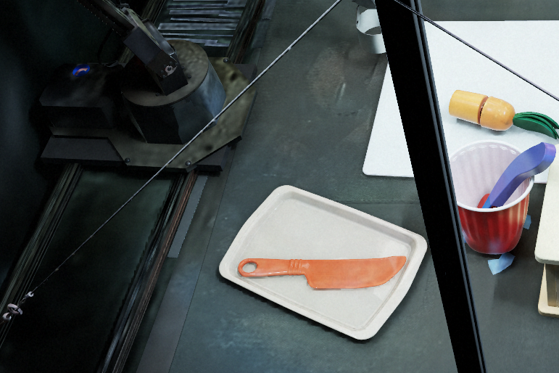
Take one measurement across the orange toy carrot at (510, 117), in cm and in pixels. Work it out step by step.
Real size: about 8.9 cm
Endpoints: (482, 110), (554, 129)
Size in pixels = sqrt((554 - 482)^2 + (129 - 110)^2) = 74 px
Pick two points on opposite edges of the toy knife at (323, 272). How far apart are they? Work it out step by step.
Real size: about 18.8 cm
Endpoints: (240, 274), (398, 271)
Size in pixels = sqrt((398 - 240)^2 + (274 - 271)^2) = 158 px
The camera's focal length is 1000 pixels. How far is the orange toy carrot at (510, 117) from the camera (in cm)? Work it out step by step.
Distance from the camera = focal length * real size / size in pixels = 1000 * 8.9 / 74 = 120.3 cm
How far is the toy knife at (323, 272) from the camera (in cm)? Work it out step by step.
Distance from the camera = focal length * real size / size in pixels = 1000 * 18.8 / 158 = 119.0 cm
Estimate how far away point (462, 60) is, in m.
1.355
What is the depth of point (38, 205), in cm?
140.5
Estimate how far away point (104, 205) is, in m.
1.335
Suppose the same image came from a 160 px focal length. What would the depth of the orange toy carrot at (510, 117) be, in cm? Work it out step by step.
Distance from the camera = focal length * real size / size in pixels = 160 * 8.9 / 74 = 19.2 cm
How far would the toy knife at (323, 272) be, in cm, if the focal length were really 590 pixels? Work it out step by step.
Distance from the camera = focal length * real size / size in pixels = 590 * 18.8 / 158 = 70.2 cm
